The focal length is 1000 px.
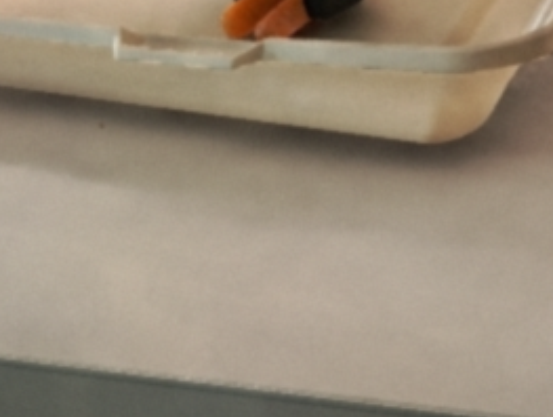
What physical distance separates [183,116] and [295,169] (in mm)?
41

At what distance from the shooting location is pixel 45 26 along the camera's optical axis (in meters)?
0.222

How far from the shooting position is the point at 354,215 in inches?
7.99

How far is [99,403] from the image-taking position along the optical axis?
0.548 ft

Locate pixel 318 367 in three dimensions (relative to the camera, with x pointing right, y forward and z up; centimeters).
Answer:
(0.7, 16.2, -2.6)

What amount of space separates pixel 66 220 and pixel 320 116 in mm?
61

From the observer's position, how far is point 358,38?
26.3 centimetres

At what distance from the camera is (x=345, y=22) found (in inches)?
10.71

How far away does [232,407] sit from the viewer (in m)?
0.161

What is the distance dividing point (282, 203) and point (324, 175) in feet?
0.047

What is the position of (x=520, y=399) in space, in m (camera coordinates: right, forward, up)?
(0.037, 0.154, -0.029)

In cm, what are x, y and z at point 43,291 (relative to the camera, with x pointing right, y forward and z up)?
(-4.4, 18.4, -1.6)

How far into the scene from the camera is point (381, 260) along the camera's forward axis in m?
0.189

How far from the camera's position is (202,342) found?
16.9cm

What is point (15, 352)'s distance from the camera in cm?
16.9
